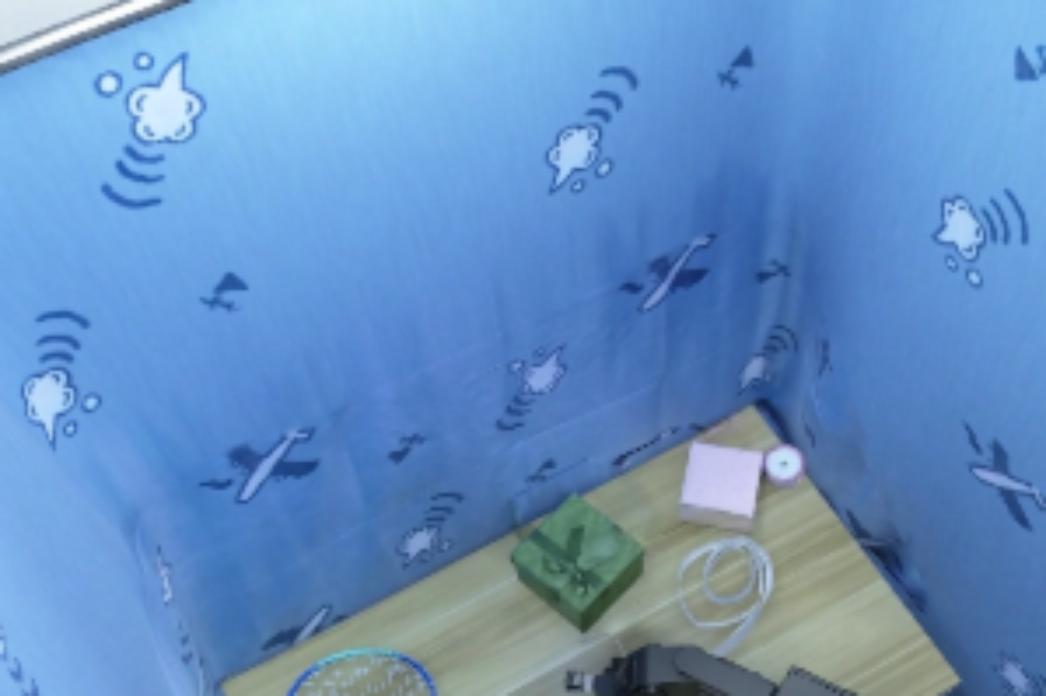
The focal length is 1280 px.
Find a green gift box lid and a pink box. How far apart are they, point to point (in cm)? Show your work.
Green gift box lid: at (606, 554), depth: about 202.1 cm
Pink box: at (708, 484), depth: about 212.2 cm
Difference across the image: about 19.9 cm
Depth difference = 212.2 - 202.1 = 10.1 cm
Distance = sqrt(difference across the image^2 + depth difference^2) = sqrt(19.9^2 + 10.1^2) = 22.3 cm
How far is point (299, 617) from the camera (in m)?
2.01
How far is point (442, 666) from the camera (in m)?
2.04
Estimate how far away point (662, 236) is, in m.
1.75
